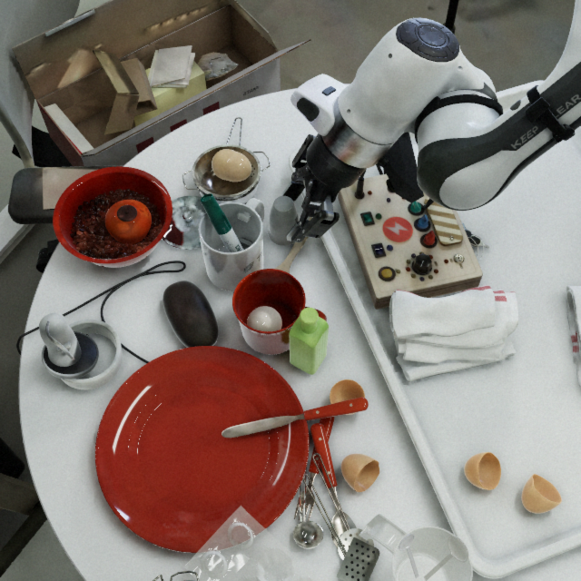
What is the distance between the camera and point (241, 478)?
Options: 96.1 cm | 150.8 cm
=> 96.1 cm
I'd like the distance from the camera to the white towel at (458, 329).
Options: 177.1 cm | 98.9 cm
=> 98.9 cm
which one is more distant point (3, 369) or the red bowl at (67, 209)
Options: the red bowl at (67, 209) | point (3, 369)
=> point (3, 369)
